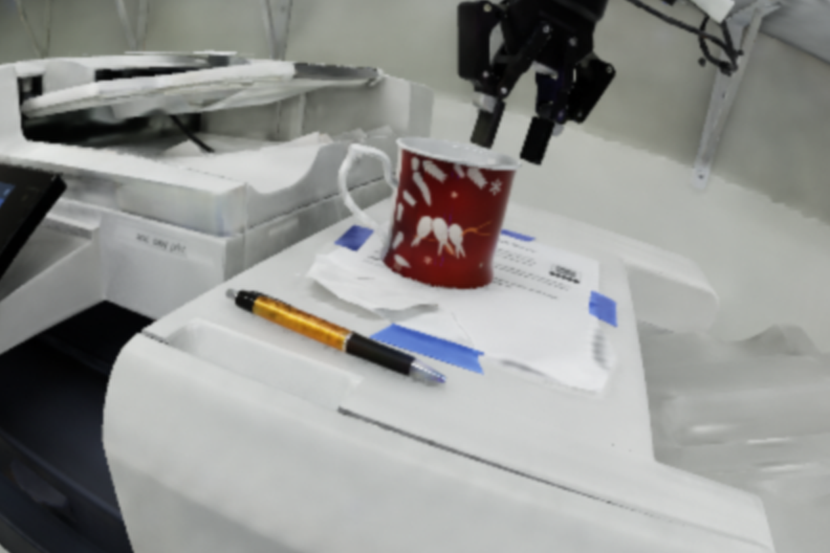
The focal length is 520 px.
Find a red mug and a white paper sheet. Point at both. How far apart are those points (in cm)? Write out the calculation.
Red mug: pixel (446, 180), depth ≈ 32.8 cm
White paper sheet: pixel (565, 341), depth ≈ 32.7 cm
Difference in the image plane ≈ 13.1 cm
Depth difference = 32.8 − 32.7 = 0.1 cm
Straight-line distance = √(difference in the image plane² + depth difference²) = √(13.1² + 0.1²) = 13.1 cm
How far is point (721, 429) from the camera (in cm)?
38.1
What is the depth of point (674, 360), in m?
0.480
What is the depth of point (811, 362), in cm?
38.6
